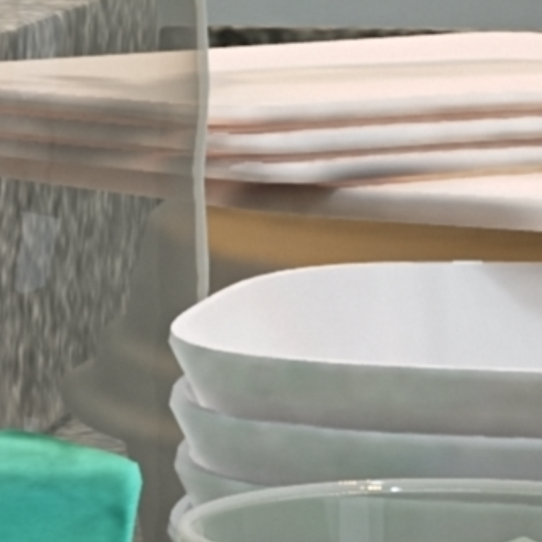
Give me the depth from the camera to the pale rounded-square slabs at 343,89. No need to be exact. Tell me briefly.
Maybe 37 inches.
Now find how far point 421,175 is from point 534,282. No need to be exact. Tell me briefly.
Estimated: 2 inches.
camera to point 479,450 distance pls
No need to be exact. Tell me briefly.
30 inches from the camera.
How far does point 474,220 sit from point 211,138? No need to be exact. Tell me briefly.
Close to 2 inches.
